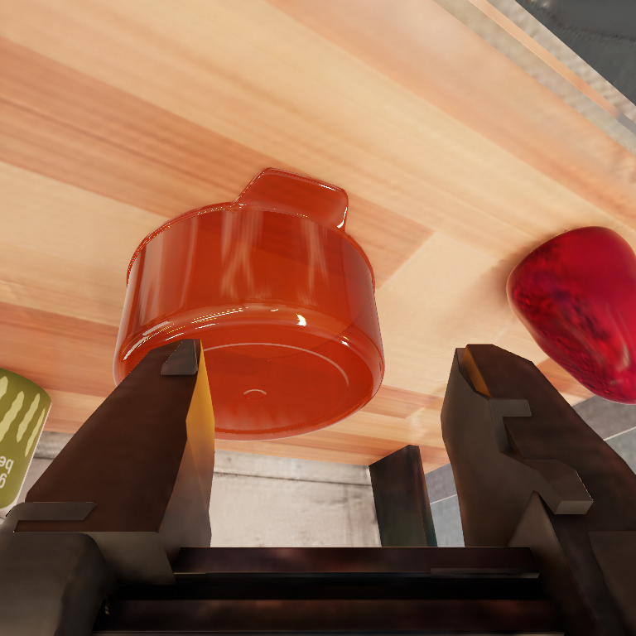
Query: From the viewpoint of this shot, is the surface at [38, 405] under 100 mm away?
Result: No
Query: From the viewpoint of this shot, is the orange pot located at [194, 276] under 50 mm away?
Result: No
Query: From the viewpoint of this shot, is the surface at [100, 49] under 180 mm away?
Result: Yes
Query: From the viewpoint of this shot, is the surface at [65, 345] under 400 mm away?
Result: Yes
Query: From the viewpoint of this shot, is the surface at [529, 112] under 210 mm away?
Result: Yes
